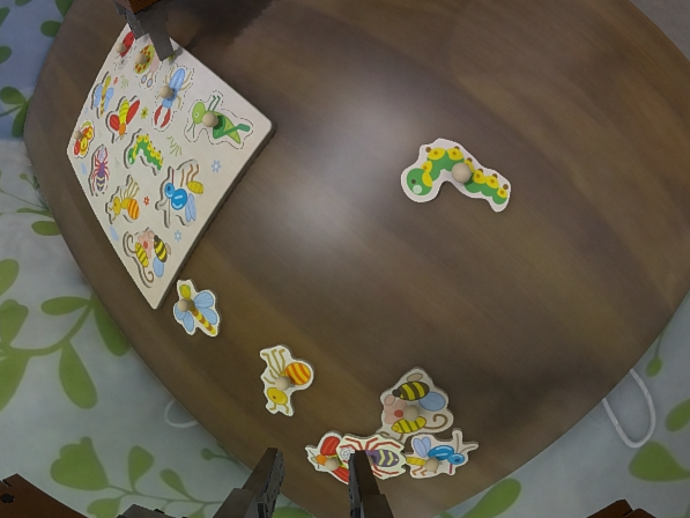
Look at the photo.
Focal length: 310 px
The estimated depth of the surface at column 372, row 362 from the camera is 226 mm.
Going straight from the surface at column 415, row 13 to the puzzle board at column 176, row 175 covers 242 mm.
The 3D distance between the surface at column 317, row 116 and the surface at column 342, row 503 comes to 373 mm.
Looking at the surface at column 415, row 13 and the surface at column 342, row 503, what sits nearer the lens is the surface at column 415, row 13.
The surface at column 539, row 349 and the surface at column 385, row 297 sit about 122 mm from each other.
The camera depth at the puzzle board at column 176, row 175 is 247 mm.
The camera's distance to the surface at column 539, row 349 comes out to 189 mm.
The image puts the surface at column 291, row 200 at a depth of 223 mm.
